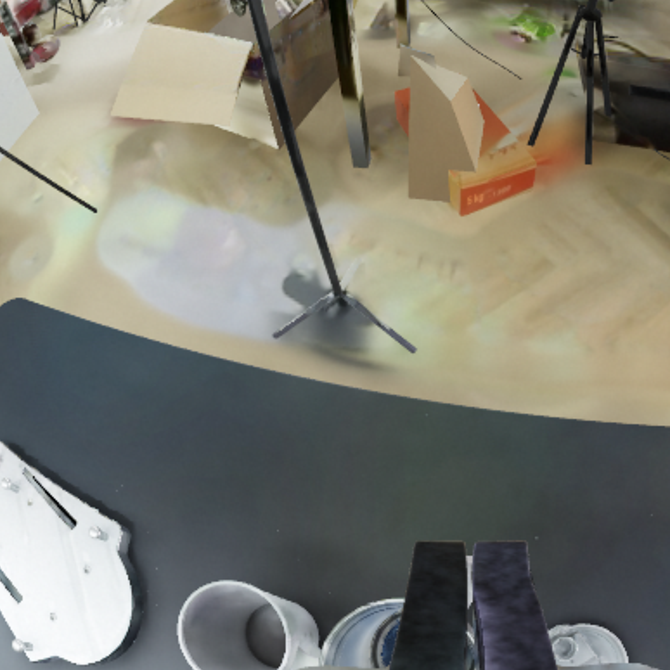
How far apart are the point at [345, 399] and the metal mounting plate @ [89, 575] in real space, point to point? (in cm)
=> 33.1
Checking: how far is the metal mounting plate @ [89, 575] from my camera right now? (in cm)
=> 51.2
What is the depth value of the point at [386, 440]? (in cm)
=> 56.0
Tell me: the white mug @ [212, 622] or the point at [111, 336], which is nearer the camera?
=> white mug @ [212, 622]
Estimate depth: the point at [141, 631]. (in cm)
=> 49.9
Tell me the distance from the viewpoint to the point at [345, 399]. (in cm)
=> 59.1
Can you tell how far the point at [492, 447] is from the camera? (in cm)
=> 53.6
